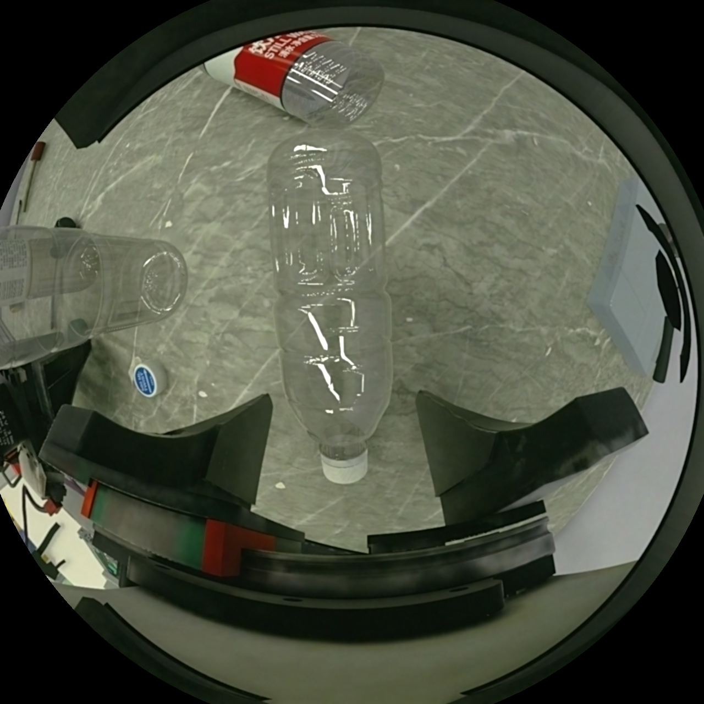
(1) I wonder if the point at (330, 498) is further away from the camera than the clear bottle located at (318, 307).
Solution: Yes.
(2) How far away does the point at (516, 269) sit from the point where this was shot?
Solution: 163 mm.
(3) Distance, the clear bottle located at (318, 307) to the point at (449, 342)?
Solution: 109 mm.
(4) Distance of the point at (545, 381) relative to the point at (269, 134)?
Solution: 301 mm.
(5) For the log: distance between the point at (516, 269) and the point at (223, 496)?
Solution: 227 mm.
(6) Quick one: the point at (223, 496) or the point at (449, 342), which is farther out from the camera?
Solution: The point at (449, 342).
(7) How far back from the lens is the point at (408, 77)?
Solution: 123 mm.
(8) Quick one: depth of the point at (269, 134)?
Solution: 139 mm.
